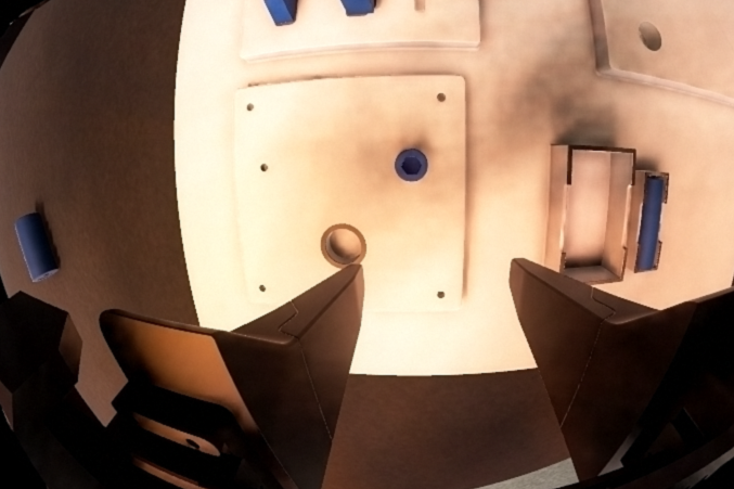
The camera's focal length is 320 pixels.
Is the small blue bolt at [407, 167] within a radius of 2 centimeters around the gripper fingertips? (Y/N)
N.

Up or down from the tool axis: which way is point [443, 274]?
Down.

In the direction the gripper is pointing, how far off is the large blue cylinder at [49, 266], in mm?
About 38 millimeters.

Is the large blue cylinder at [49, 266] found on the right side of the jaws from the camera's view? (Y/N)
N.

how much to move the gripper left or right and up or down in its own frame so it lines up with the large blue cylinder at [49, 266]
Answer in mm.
Left by 338 millimeters, then down by 47 millimeters.

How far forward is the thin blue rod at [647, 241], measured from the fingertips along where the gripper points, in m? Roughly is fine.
About 0.03 meters.

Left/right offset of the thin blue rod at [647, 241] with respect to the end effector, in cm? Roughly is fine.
Right by 12 centimeters.

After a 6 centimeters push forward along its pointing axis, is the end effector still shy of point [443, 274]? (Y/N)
N.

